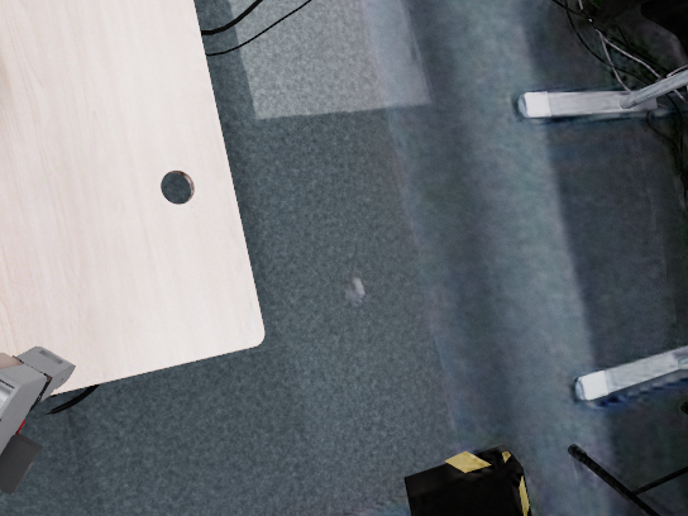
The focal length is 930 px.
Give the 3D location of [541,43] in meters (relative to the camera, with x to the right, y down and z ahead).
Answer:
(0.531, -0.574, 2.524)

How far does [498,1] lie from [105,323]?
1594 mm

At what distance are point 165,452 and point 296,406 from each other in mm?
310

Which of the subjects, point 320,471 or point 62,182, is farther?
point 320,471

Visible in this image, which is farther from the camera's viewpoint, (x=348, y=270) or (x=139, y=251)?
(x=348, y=270)

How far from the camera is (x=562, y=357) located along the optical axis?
2.41 m

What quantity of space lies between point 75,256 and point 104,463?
719mm

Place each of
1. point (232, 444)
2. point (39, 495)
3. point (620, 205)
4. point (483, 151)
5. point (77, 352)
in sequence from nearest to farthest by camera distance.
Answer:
1. point (77, 352)
2. point (39, 495)
3. point (232, 444)
4. point (483, 151)
5. point (620, 205)

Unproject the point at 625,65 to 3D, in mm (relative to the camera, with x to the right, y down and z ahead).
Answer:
(794, -543, 2654)

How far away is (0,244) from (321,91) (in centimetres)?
110.6

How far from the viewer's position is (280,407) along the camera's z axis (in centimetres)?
204.2

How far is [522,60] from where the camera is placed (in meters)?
2.49

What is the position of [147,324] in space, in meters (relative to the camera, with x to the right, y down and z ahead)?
(-0.277, 0.094, 1.311)

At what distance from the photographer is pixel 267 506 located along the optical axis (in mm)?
1997

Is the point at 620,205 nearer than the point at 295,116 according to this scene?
No

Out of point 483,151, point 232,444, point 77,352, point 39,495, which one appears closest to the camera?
point 77,352

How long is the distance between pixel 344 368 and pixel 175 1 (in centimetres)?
99.8

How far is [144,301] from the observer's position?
131.4 centimetres

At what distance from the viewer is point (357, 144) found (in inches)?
87.46

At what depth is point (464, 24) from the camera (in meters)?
2.41

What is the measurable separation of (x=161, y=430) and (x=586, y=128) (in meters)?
1.41

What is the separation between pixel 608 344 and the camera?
2491mm

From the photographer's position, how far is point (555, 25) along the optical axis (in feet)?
8.38
